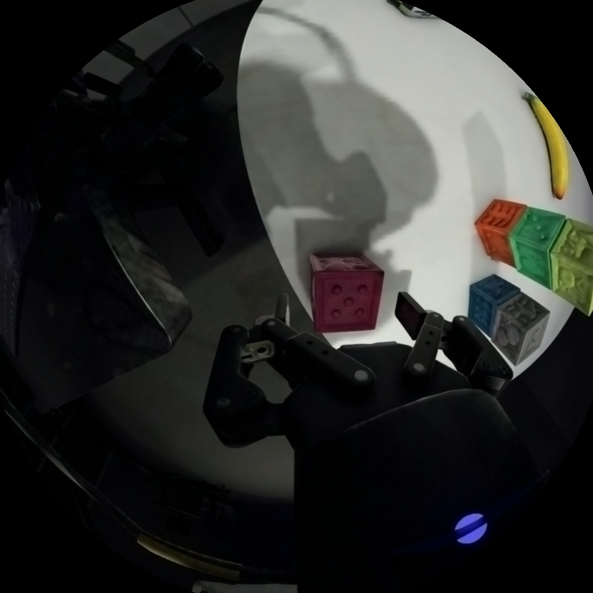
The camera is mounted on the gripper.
**Question:** From this vantage point, how far off is the dark blue block located at (x=483, y=303)? Roughly is fine. Tell me briefly.
**Answer:** That's 8 inches.

**Question:** Guess how far the spot at (x=138, y=385) is from the lens. Roughly is fine. Tell me briefly.
**Answer:** 54 inches or so.

**Question:** What's the length of the vector from the grey block located at (x=511, y=333) to the dark blue block located at (x=483, y=303)? Roughly is fine. Tell me briefly.
**Answer:** It comes to 2 inches.

